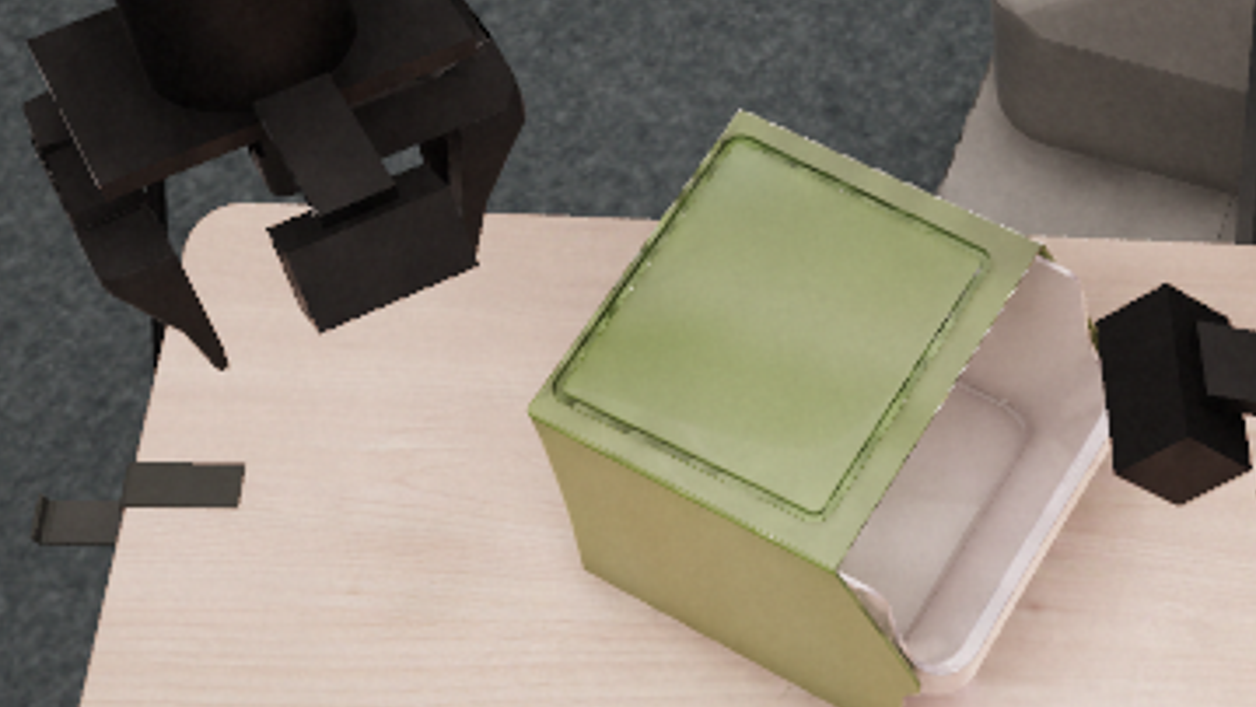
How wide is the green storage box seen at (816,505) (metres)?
0.175 m

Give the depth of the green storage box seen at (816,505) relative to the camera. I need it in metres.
0.948 m

